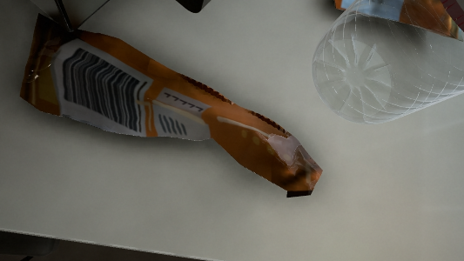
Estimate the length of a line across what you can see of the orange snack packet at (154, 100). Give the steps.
Physical size ≈ 13.6 cm
Edge pixels: (28, 57), (309, 154)
Apparent size = √((309 − 28)² + (154 − 57)²) = 297 px
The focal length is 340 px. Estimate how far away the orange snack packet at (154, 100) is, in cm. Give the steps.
Depth = focal length × physical size / apparent size = 340 × 13.6 / 297 = 15.6 cm
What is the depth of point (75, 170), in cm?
16.0
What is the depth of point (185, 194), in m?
0.169
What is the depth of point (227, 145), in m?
0.156
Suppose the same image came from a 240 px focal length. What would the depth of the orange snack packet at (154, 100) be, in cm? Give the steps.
Depth = focal length × physical size / apparent size = 240 × 13.6 / 297 = 11.0 cm
